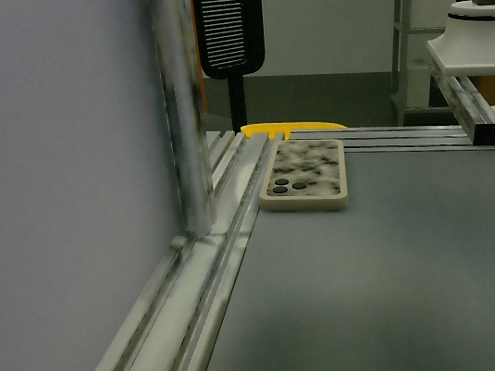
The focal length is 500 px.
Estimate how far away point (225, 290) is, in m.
0.32
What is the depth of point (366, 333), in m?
0.28
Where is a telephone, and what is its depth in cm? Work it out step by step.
Pixel: (292, 170)
Edge pixels: (264, 174), (345, 174)
Size in the image = 345 − 264 = 81 px
True size ≈ 7.5 cm
Depth = focal length × true size / size in the image = 500 × 7.5 / 81 = 46.3 cm
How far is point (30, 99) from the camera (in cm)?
21.0
